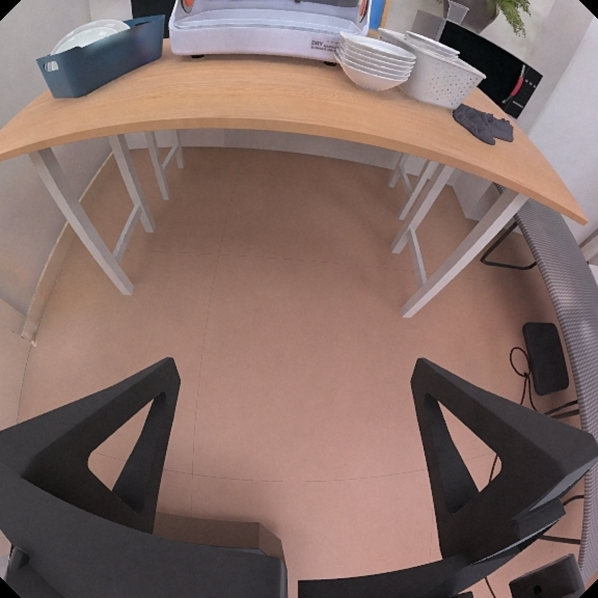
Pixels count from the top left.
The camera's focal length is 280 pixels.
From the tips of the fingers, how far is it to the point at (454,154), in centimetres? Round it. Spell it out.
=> Thirty-five centimetres.
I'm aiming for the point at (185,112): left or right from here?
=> Left.
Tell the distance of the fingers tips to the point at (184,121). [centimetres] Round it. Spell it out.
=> Thirty-one centimetres.
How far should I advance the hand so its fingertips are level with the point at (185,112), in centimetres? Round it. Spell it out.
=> Twenty-five centimetres.
